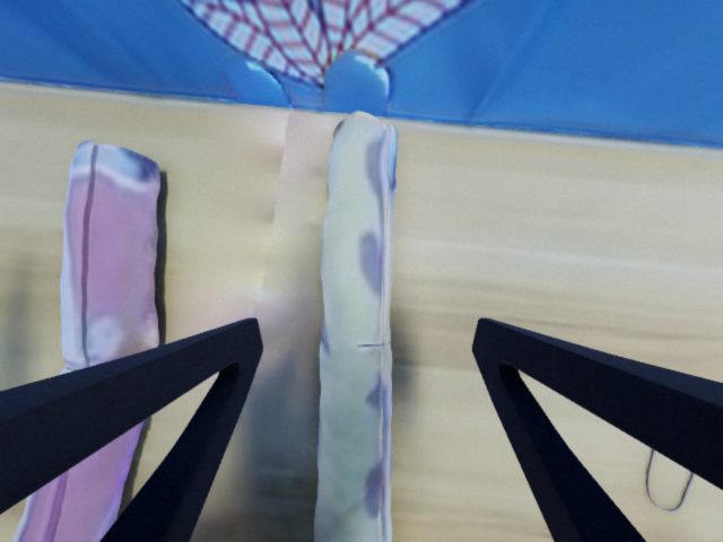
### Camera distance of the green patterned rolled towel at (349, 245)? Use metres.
About 0.123 m.

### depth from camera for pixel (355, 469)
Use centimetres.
About 11.7 cm.

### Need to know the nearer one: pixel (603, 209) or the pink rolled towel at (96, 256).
The pink rolled towel at (96, 256).

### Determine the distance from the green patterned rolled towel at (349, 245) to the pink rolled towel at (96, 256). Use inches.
About 5.8 in.

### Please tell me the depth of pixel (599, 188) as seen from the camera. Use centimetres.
About 16.5 cm.

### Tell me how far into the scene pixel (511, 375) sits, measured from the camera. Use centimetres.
About 6.3 cm.

